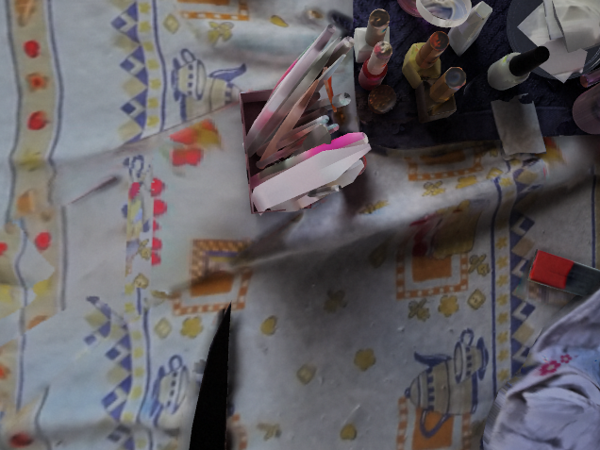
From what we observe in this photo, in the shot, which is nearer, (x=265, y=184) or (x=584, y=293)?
(x=265, y=184)

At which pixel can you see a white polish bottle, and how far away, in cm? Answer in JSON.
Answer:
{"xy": [507, 80], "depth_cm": 49.5}

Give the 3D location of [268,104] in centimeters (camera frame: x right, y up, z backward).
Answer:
(-2.5, 9.3, -43.5)

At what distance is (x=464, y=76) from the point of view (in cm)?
44.2

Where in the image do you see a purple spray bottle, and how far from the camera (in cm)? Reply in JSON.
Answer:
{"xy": [597, 112], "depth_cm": 49.3}

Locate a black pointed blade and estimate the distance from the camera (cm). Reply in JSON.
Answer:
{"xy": [205, 428], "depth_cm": 53.0}

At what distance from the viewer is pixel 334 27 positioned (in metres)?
0.332

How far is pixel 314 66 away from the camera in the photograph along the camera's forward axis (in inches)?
14.08

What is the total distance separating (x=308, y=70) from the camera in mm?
367

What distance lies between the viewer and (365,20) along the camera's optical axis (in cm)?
52.9

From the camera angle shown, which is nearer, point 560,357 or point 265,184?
point 265,184

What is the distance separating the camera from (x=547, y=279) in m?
0.529

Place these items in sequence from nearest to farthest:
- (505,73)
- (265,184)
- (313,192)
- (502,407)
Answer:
(313,192) < (265,184) < (505,73) < (502,407)

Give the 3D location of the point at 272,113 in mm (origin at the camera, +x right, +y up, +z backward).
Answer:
(-22, 87, -442)

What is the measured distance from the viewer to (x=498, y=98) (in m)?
0.530

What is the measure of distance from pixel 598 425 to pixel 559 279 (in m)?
0.129

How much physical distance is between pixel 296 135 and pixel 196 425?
0.295m

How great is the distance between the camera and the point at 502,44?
0.531m

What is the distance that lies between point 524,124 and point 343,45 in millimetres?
258

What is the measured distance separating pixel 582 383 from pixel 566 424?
0.132 ft
